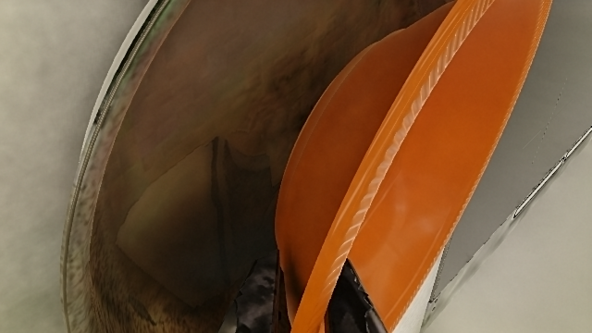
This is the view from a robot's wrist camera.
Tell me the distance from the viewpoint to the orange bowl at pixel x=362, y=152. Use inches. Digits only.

4

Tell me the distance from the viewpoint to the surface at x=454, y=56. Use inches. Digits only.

8

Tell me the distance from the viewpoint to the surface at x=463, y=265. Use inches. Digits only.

22

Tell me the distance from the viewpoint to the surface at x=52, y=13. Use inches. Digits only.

4

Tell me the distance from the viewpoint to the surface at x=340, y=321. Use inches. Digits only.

4

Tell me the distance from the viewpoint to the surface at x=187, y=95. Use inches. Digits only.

6

